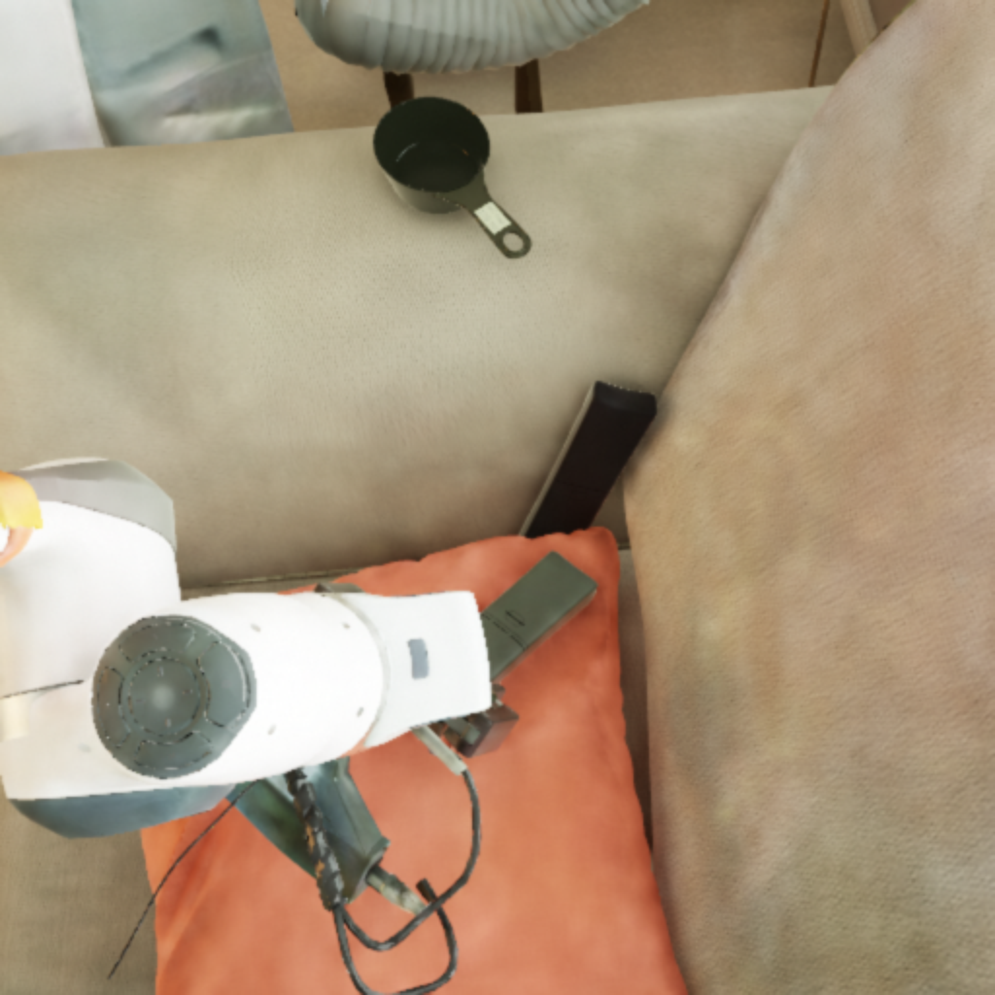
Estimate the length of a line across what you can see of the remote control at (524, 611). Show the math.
True size ≈ 4.6 cm
Edge pixels: (506, 591), (549, 639)
Size in pixels = √((549 - 506)² + (639 - 591)²) = 64 px
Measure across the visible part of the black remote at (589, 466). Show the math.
True size ≈ 4.8 cm
Edge pixels: (561, 452), (615, 479)
Size in pixels = √((615 - 561)² + (479 - 452)²) = 60 px
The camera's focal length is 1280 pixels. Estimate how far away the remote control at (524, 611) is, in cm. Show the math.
Distance = focal length × true size / size in pixels = 1280 × 4.6 / 64 = 92.0 cm
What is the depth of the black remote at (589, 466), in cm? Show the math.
Distance = focal length × true size / size in pixels = 1280 × 4.8 / 60 = 102.4 cm
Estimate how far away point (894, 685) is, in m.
0.689
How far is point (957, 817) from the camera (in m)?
0.637
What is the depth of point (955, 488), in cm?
68.3
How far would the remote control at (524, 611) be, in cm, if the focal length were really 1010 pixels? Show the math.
Distance = focal length × true size / size in pixels = 1010 × 4.6 / 64 = 72.6 cm
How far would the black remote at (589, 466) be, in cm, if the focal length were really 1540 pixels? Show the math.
Distance = focal length × true size / size in pixels = 1540 × 4.8 / 60 = 123.2 cm
